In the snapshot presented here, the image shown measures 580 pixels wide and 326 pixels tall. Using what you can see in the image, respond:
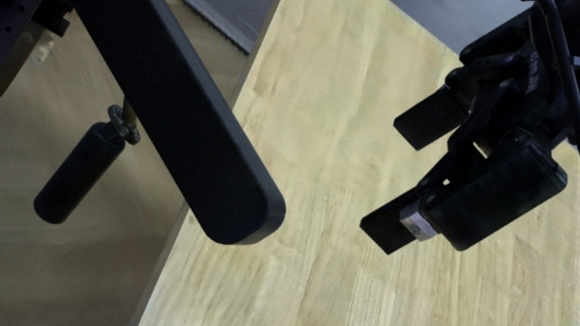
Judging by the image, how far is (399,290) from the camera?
1.116m

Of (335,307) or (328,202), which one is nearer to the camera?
(335,307)

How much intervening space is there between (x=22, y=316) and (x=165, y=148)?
1.268m

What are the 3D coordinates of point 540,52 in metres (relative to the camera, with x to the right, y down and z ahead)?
(0.108, -0.048, 0.459)

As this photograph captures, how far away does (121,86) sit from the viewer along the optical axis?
45.0cm

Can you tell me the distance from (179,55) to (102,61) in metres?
1.644

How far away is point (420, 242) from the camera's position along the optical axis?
1.183 meters

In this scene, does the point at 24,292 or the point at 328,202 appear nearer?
the point at 328,202

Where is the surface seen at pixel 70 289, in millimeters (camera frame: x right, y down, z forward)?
(-351, 202, 1718)

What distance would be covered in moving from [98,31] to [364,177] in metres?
0.754

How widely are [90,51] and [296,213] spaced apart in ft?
3.515

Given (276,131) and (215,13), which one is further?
(215,13)

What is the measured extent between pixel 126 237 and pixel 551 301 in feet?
2.713

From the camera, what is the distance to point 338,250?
109.2cm

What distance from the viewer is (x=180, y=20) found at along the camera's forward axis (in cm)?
226.8

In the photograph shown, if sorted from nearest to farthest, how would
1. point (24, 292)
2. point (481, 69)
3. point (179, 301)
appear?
point (481, 69) < point (179, 301) < point (24, 292)

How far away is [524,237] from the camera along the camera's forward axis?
1316mm

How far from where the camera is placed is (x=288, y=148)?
113.4 cm

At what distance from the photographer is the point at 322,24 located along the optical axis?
1306mm

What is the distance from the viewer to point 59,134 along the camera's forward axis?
6.185 feet

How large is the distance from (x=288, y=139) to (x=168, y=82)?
69.9 cm

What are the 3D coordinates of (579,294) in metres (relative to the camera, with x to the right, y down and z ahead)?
(0.359, 0.163, 1.320)

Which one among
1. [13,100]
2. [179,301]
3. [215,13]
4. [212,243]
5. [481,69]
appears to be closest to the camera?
[481,69]
